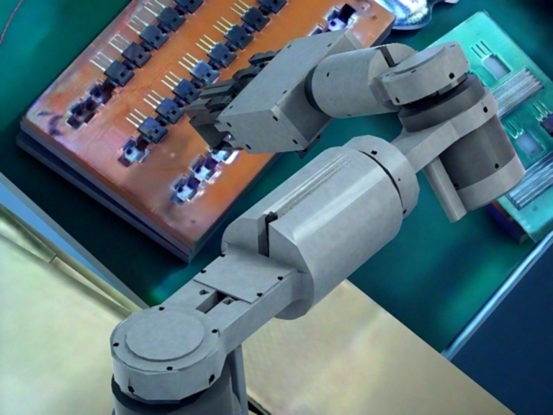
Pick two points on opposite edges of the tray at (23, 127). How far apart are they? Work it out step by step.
True size ≈ 18.9 cm
Edges: (20, 122), (191, 255)
Size in pixels = √((191 - 20)² + (255 - 122)²) = 217 px
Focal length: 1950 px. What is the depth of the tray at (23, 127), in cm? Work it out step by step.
Distance from the camera = focal length · true size / size in pixels = 1950 · 18.9 / 217 = 169.8 cm
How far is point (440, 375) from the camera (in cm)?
136.8
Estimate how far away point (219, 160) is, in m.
1.665
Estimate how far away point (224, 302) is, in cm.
114.7
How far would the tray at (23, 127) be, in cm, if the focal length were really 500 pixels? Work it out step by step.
Distance from the camera = focal length · true size / size in pixels = 500 · 18.9 / 217 = 43.5 cm
